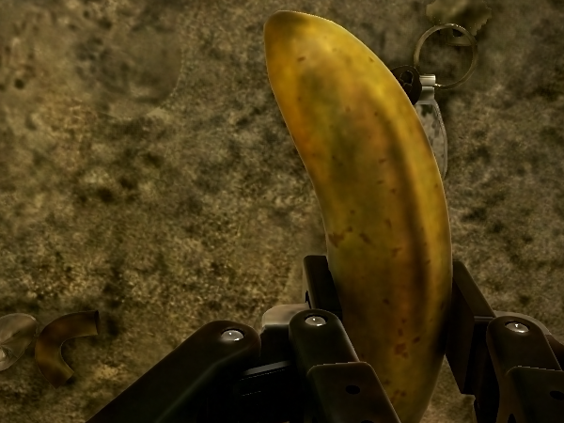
### I'd like the distance from the camera to the banana at 383,289.
1: 0.226 meters
2: 0.140 meters
2

### what's the real distance the banana at 383,289 to the spot at pixel 181,365
1: 0.116 meters
2: 0.029 meters
3: 0.230 meters
4: 0.058 meters
4

### In this picture, how far from the camera is the spot at pixel 558,209?
1: 0.113 meters
2: 0.526 meters
3: 1.137 meters
4: 0.244 meters
4

